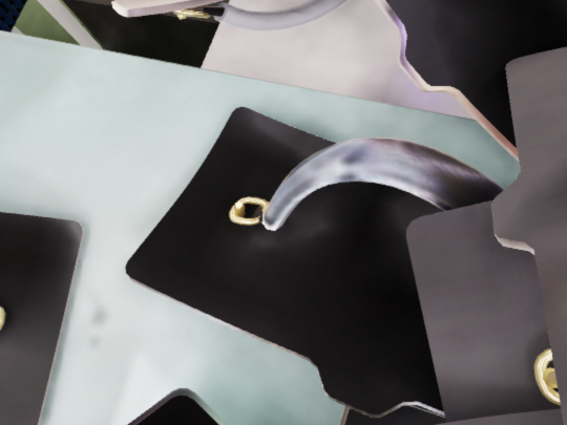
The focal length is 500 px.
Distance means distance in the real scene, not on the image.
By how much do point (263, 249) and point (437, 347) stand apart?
0.347 ft

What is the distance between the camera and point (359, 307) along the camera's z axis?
0.229 meters

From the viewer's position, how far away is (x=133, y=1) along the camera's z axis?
12.74 inches

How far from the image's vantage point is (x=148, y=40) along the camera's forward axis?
1.155 metres

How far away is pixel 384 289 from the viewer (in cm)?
23.4

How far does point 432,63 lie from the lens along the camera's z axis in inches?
10.15

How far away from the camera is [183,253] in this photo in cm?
25.4

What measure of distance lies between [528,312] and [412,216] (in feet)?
0.311

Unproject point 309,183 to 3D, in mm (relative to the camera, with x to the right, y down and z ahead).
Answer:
(12, -13, 221)

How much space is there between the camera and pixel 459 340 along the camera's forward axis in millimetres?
175

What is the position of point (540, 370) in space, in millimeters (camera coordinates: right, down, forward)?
(82, 50, 160)

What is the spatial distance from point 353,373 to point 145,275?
109 mm

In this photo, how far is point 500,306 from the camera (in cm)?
17.4

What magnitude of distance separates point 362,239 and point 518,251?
88 mm

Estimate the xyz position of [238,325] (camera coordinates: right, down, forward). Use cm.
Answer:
(-2.0, 5.2, 22.9)

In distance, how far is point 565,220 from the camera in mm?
152
